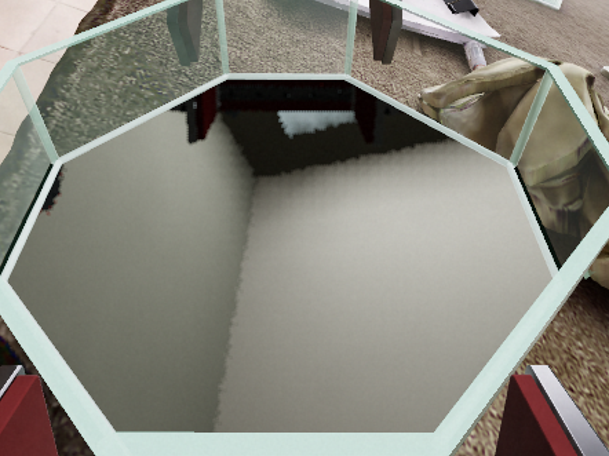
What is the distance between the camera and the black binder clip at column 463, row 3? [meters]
About 0.464 meters
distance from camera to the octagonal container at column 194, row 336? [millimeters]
About 124 millimeters
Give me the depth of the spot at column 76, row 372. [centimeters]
About 11.8 centimeters
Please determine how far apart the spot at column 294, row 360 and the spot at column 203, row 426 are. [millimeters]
About 24 millimeters
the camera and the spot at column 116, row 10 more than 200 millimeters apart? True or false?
True
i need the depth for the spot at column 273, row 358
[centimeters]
About 12.1 centimeters
